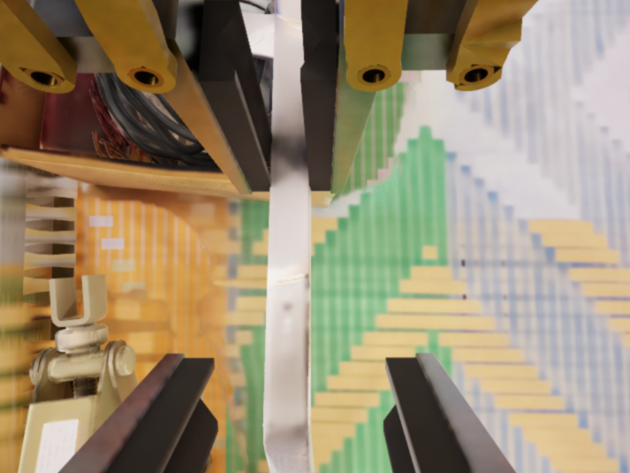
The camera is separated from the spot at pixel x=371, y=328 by 291mm.
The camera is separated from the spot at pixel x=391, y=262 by 293mm.
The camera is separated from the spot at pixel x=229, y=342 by 292mm.
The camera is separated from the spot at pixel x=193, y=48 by 81mm.
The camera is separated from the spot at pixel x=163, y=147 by 217mm.
